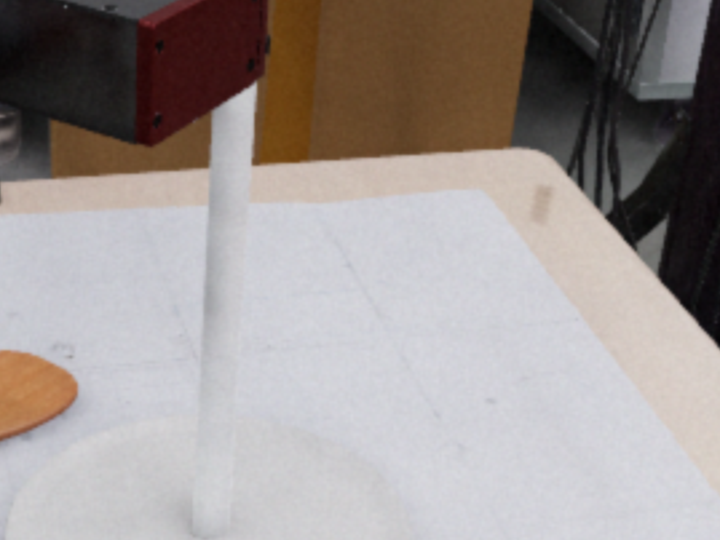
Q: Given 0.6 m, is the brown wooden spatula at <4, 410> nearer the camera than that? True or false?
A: False.
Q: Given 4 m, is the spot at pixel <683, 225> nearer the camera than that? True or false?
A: True.
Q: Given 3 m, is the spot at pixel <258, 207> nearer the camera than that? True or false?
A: True.
